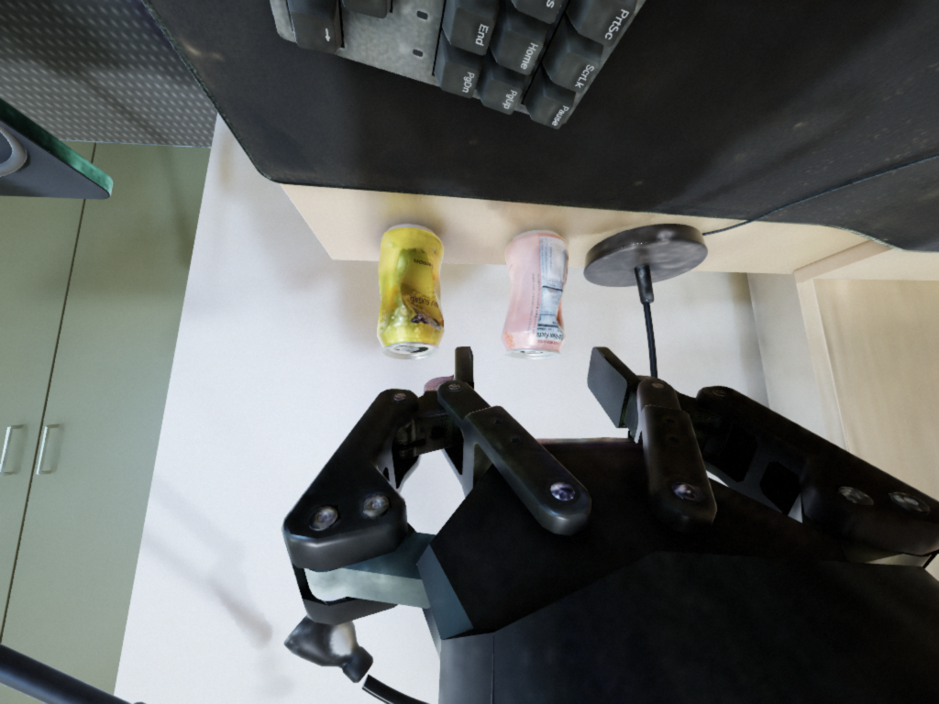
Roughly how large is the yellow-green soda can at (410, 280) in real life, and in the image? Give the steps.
True size ≈ 13.0 cm
Edges: (410, 224), (410, 359)
Apparent size = 359 - 224 = 135 px
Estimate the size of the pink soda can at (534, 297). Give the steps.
True size ≈ 12.9 cm
Edges: (532, 359), (537, 230)
Apparent size = √((537 - 532)² + (359 - 230)²) = 129 px
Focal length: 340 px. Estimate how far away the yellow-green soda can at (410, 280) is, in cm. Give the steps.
Distance from the camera = focal length × true size / apparent size = 340 × 13.0 / 135 = 32.7 cm
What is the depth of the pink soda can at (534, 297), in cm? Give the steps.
Distance from the camera = focal length × true size / apparent size = 340 × 12.9 / 129 = 34.0 cm
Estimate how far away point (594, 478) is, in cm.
8.3
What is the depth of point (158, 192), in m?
1.157
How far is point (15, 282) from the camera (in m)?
1.065
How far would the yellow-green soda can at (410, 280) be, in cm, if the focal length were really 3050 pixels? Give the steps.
Distance from the camera = focal length × true size / apparent size = 3050 × 13.0 / 135 = 293.7 cm
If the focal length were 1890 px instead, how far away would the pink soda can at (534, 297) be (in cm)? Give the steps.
Distance from the camera = focal length × true size / apparent size = 1890 × 12.9 / 129 = 189.0 cm
